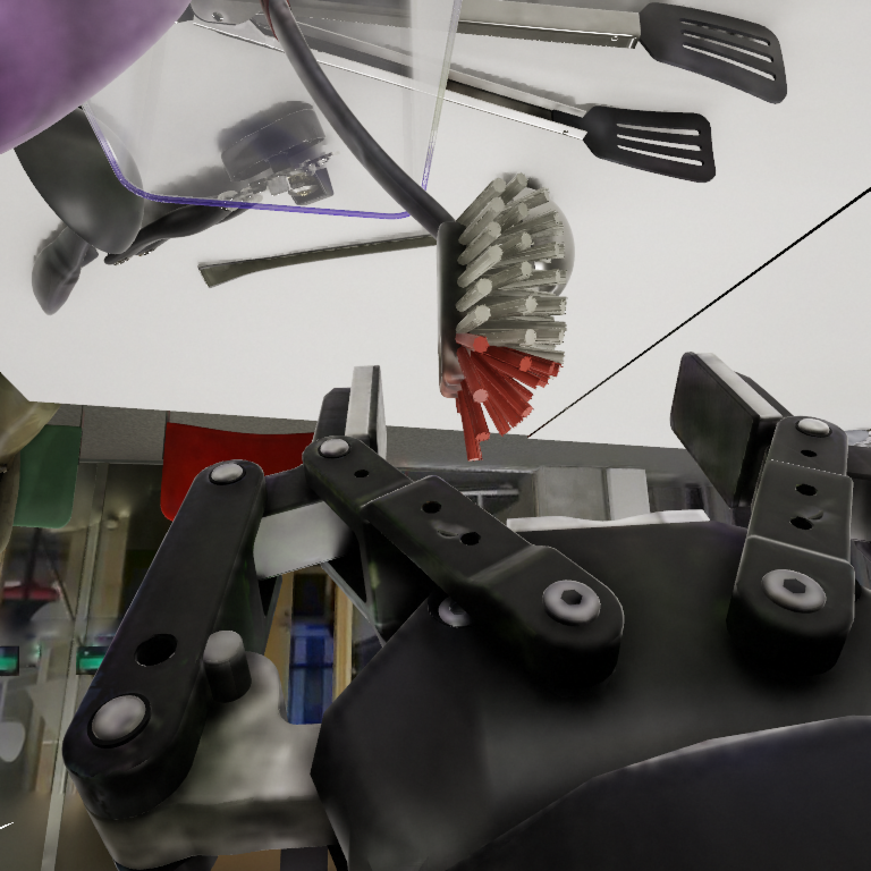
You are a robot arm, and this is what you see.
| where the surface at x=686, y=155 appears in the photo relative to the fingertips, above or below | above |
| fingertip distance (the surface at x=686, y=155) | 30 cm |
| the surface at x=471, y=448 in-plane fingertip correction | left: 1 cm; down: 3 cm |
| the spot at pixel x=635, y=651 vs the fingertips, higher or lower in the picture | lower |
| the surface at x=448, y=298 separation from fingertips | 5 cm |
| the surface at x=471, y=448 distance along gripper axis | 2 cm |
